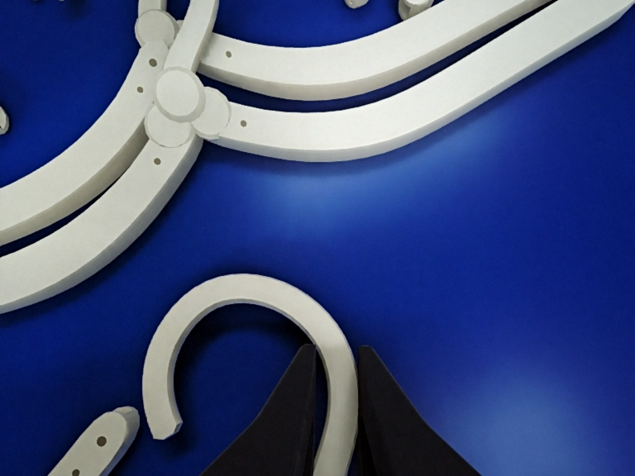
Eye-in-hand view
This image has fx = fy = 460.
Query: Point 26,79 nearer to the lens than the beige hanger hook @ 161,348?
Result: No
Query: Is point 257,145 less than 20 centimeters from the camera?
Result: Yes
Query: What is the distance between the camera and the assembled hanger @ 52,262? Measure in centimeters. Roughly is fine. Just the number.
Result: 12
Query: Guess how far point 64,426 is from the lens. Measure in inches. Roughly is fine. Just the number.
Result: 5
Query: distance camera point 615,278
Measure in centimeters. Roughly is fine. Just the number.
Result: 12
